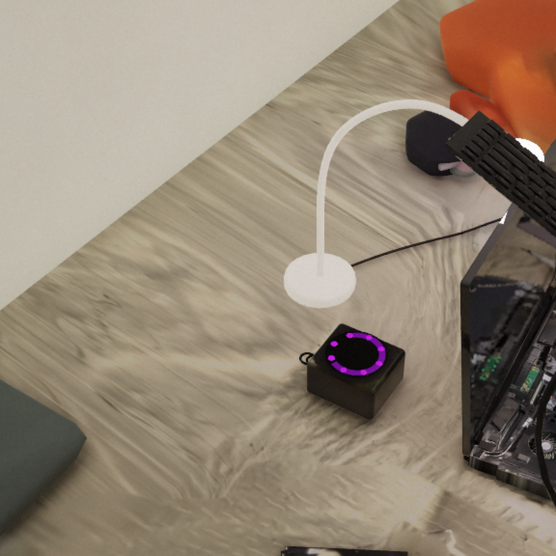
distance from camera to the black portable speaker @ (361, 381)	1.2 m
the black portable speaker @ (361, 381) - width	0.1 m
